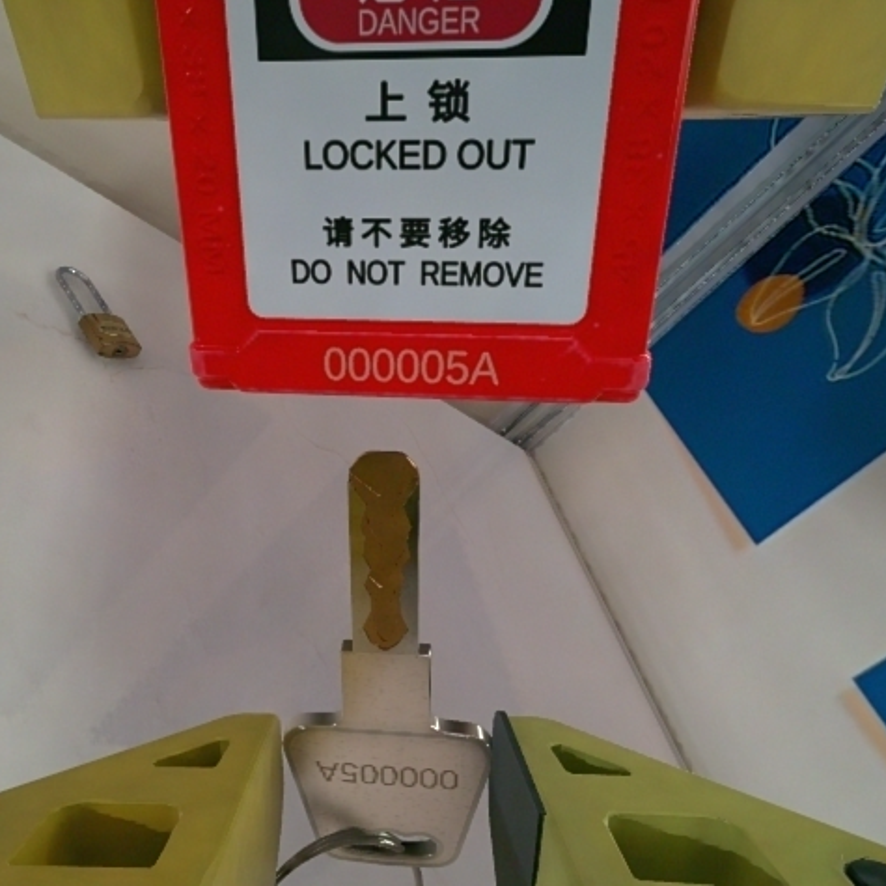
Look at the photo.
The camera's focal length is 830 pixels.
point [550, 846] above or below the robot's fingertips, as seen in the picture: below
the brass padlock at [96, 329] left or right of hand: left
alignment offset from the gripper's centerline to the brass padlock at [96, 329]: left: 16.9 cm, down: 7.4 cm
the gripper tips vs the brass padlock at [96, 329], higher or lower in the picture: lower
